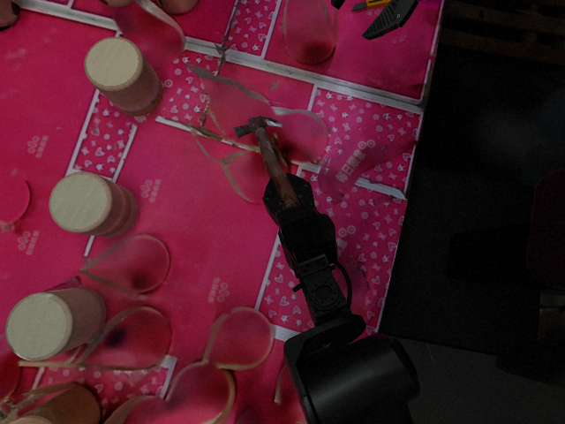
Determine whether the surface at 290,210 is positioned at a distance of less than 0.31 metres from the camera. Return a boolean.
false
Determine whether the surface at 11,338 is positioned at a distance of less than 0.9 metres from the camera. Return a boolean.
true
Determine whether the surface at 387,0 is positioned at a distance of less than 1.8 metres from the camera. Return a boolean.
true
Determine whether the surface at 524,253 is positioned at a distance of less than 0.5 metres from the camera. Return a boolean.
false
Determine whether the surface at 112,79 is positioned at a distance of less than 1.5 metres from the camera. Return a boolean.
true
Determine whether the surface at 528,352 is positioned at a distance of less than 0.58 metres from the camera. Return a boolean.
false
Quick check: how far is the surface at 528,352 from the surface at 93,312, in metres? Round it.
1.25 metres
